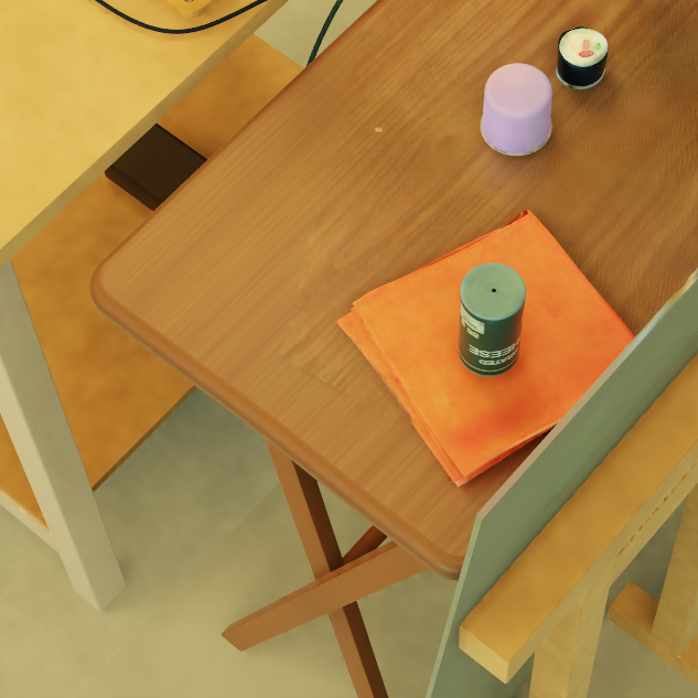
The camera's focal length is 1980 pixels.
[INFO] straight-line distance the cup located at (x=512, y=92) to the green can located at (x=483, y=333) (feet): 0.7
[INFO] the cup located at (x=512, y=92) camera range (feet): 4.4
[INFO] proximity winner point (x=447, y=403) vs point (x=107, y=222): point (x=447, y=403)
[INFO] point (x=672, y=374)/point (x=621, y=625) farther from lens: point (x=621, y=625)
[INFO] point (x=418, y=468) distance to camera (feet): 4.1
